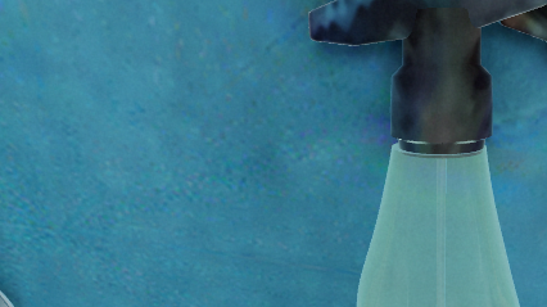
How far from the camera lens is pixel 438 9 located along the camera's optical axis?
0.343 feet

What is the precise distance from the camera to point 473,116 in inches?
4.10

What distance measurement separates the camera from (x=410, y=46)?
0.369 feet

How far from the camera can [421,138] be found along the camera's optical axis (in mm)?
109

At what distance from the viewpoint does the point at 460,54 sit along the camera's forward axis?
105mm

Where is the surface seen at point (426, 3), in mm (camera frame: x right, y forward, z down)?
(42, 107, -40)

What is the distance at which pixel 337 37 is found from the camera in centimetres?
11.9

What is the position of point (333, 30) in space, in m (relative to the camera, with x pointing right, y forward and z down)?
(0.019, 0.119, -0.034)

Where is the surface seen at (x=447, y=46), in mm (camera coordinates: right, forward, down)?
(47, 105, -29)

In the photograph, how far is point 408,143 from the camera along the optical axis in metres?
0.12

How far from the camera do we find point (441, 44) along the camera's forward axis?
0.11 m

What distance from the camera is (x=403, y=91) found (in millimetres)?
112
